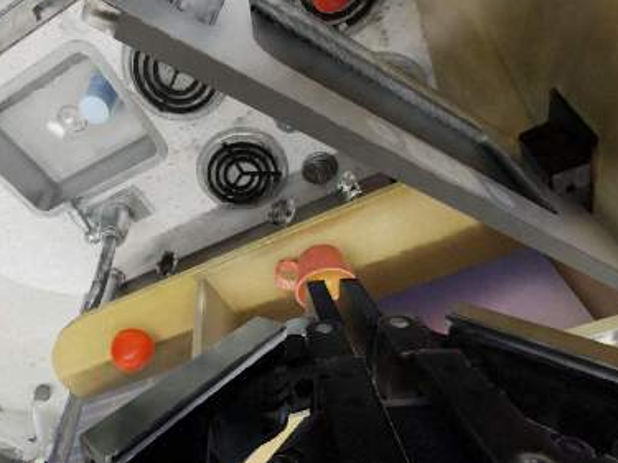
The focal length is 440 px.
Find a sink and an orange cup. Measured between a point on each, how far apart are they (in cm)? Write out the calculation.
Sink: pixel (70, 159), depth ~ 69.5 cm
Orange cup: pixel (312, 262), depth ~ 39.7 cm
Offset across the image ~ 37.6 cm
Depth offset = 69.5 - 39.7 = 29.8 cm
Straight-line distance = sqrt(offset across the image**2 + depth offset**2) = sqrt(37.6**2 + 29.8**2) = 48.0 cm
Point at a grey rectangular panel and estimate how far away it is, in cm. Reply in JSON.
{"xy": [444, 160], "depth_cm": 19.8}
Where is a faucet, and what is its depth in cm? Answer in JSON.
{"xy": [109, 247], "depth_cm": 60.4}
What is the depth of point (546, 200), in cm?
25.5
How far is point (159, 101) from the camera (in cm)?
56.2
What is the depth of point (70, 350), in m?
0.522
